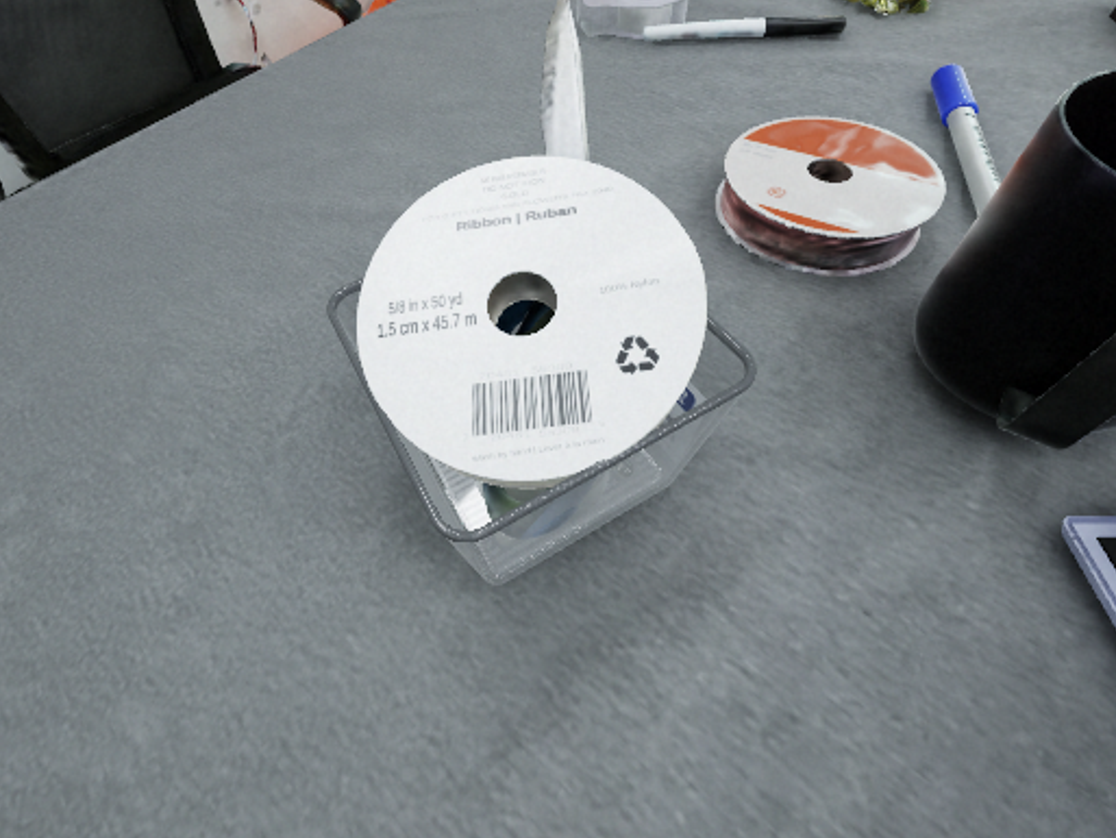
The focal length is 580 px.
In reality, the ribbon spool at pixel <581, 238> is 9.8 centimeters wide.
From the viewpoint of this photo, the ribbon spool at pixel <581, 238> is 16.8 centimeters away.
